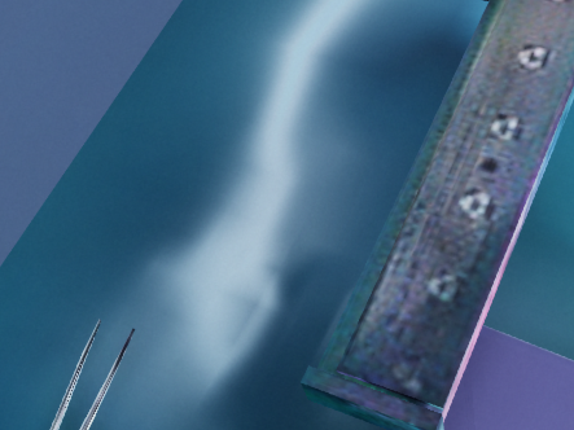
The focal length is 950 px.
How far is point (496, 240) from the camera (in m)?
0.28
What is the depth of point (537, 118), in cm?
29.3
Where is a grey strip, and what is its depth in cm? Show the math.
Position in the image: (447, 187)
Edge pixels: (418, 151), (534, 196)
Span in pixels = √((534 − 418)² + (196 − 151)²) = 124 px
Real span ≈ 3.8 cm
Distance from the camera = focal length × real span ÷ span in pixels = 950 × 3.8 ÷ 124 = 29.1 cm
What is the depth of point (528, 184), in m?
0.28
